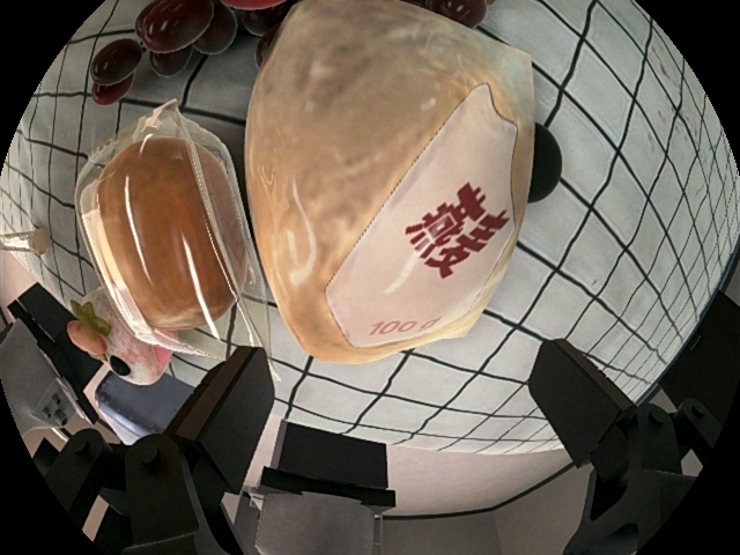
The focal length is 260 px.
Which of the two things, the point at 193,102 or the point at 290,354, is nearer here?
the point at 193,102

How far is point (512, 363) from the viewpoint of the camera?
5.67 inches

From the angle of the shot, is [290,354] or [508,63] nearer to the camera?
[508,63]

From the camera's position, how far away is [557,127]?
8.1 centimetres

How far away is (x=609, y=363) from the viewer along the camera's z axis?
0.158 metres

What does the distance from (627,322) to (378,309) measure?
21.1 centimetres

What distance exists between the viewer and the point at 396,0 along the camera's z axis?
38 mm

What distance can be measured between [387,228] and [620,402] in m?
0.071

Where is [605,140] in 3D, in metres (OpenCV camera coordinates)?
(0.117, -0.068, 0.081)

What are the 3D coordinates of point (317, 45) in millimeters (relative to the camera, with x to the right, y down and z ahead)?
(-12, -54, 44)

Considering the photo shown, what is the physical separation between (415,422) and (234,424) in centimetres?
15.6

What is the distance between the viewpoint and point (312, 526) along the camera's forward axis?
7.57 inches

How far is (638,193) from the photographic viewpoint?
0.091m

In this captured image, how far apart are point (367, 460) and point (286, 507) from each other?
12.1cm

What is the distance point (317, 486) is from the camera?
23.9cm

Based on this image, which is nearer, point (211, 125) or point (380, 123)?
point (380, 123)

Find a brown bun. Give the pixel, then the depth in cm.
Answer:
(148, 178), 5.0 cm

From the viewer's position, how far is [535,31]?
0.061 m
